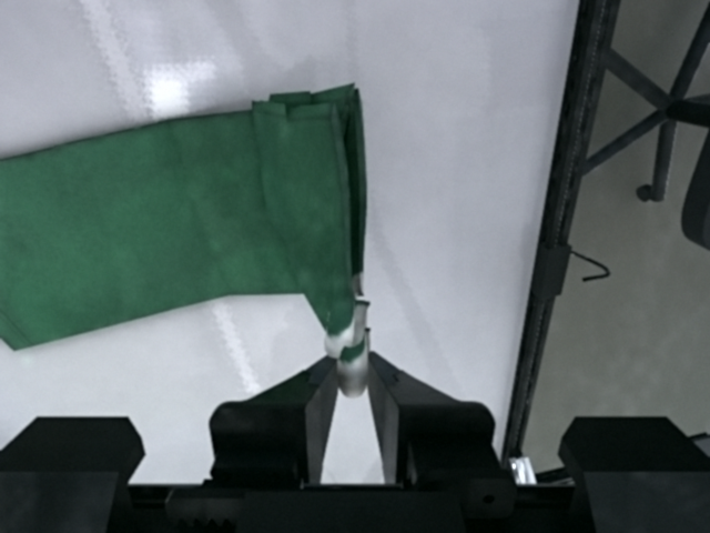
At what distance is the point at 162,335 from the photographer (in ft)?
1.21

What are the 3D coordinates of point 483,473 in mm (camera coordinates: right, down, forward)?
(32, 52, 98)

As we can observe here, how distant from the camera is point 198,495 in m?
0.10

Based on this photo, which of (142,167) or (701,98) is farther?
(701,98)

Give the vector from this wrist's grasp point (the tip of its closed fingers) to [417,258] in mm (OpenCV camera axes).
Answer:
(61, -51, 186)

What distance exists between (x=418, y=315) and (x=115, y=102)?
1.049ft

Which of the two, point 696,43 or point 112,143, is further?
point 696,43

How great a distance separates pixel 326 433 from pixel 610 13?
1.094 feet

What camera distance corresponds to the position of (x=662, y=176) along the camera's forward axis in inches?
46.38

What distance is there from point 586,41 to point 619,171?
1215mm

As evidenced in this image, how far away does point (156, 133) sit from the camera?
0.27 m

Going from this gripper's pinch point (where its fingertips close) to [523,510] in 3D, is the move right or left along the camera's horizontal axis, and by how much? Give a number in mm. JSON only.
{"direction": "right", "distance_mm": 49}

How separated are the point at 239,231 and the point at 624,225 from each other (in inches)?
59.76

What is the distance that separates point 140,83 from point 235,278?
0.517ft

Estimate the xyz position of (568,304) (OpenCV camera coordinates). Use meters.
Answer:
(0.854, 0.153, 1.547)

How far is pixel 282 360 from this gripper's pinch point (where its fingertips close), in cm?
24.3

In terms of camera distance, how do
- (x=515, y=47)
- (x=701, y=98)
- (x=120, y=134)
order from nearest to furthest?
(x=120, y=134), (x=515, y=47), (x=701, y=98)

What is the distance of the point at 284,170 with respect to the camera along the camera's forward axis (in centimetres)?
21.3

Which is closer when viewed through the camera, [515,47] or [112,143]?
[112,143]

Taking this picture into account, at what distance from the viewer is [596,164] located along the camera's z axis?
1.12 metres

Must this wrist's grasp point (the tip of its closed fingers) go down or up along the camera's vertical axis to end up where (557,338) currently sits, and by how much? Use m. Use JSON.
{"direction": "down", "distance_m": 0.261}

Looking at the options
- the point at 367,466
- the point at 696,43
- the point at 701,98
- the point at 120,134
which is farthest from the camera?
the point at 701,98

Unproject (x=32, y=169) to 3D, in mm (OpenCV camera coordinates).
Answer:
(-223, -67, 268)

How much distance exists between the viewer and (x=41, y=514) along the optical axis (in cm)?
8.7

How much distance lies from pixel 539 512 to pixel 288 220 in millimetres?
179

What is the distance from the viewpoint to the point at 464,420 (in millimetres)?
113

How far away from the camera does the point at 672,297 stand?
1.63m
